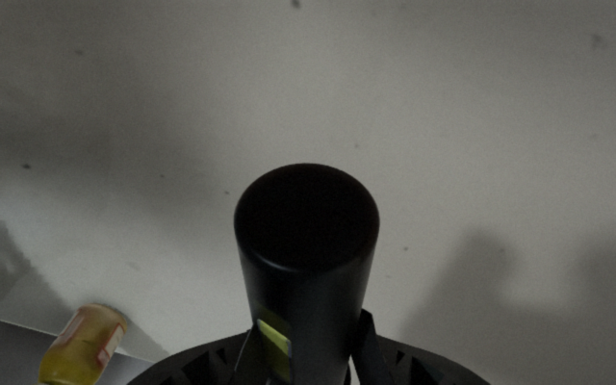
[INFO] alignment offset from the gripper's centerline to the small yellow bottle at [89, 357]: 15.5 centimetres to the left, 10.5 centimetres down
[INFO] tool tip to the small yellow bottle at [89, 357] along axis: 15.8 centimetres
